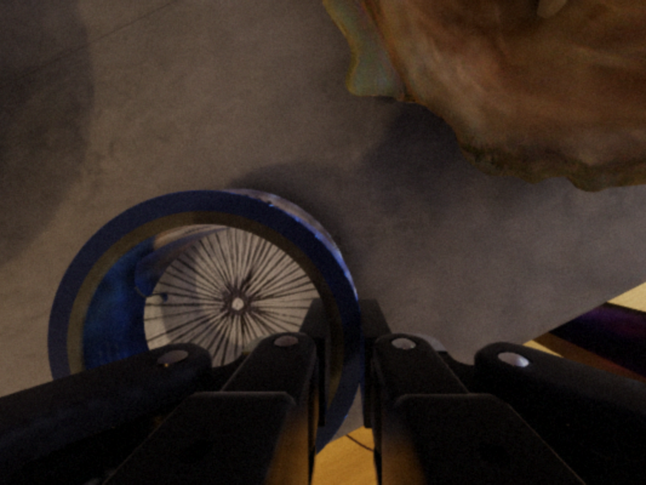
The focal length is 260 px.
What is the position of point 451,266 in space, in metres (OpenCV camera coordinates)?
(0.065, 0.012, 0.122)

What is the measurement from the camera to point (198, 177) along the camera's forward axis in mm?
129

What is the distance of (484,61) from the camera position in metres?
0.098

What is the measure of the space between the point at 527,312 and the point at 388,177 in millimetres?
97

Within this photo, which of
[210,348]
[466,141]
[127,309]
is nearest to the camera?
[466,141]

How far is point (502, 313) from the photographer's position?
0.121 meters

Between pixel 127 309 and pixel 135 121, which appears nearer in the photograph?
pixel 127 309

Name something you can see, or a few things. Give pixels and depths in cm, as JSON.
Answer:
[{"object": "blue tape", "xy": [103, 266], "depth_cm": 8.2}]

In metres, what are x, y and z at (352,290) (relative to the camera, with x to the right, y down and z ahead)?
(0.009, 0.014, 0.076)

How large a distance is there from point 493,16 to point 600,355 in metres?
0.429

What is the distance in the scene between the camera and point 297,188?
0.126 metres

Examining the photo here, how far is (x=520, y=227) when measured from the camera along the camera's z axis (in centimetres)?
11.9

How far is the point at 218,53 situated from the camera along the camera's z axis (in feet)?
0.412

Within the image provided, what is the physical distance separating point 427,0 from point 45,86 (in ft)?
0.571

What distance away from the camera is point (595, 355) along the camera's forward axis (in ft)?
1.021

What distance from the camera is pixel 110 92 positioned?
0.425 ft

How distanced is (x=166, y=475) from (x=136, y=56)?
0.167m
